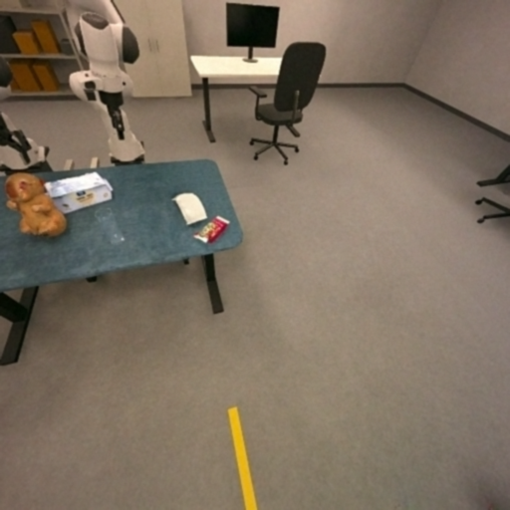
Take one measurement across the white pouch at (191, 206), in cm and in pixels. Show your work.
Physical span ≈ 9.6 cm
Edges: (182, 212), (200, 202)
Span in the image = √((200 - 182)² + (212 - 202)²) = 21 px
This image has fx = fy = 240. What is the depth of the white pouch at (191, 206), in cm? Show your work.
Distance = focal length × physical span / span in the image = 240 × 9.6 / 21 = 109.7 cm
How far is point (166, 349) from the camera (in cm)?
141.8
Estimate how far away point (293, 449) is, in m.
1.168
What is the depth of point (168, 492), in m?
1.042
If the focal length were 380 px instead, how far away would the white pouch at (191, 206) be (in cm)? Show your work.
Distance = focal length × physical span / span in the image = 380 × 9.6 / 21 = 173.7 cm
